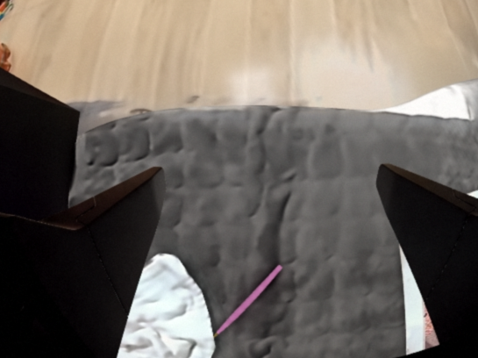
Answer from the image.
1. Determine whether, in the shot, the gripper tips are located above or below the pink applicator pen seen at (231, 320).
above
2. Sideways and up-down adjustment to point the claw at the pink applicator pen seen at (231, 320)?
left 0.033 meters, then down 0.238 meters
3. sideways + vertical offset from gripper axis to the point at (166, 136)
left 0.114 meters, then down 0.071 meters
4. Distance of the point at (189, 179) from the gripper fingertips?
0.242 meters
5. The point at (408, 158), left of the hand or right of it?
right
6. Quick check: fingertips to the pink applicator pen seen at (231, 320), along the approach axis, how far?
0.086 meters
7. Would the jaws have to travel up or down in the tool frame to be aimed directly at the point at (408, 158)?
down
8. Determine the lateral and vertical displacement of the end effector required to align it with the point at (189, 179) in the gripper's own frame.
left 0.081 meters, then down 0.114 meters
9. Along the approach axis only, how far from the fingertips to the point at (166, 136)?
0.229 meters
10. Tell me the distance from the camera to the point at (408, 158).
0.318 meters
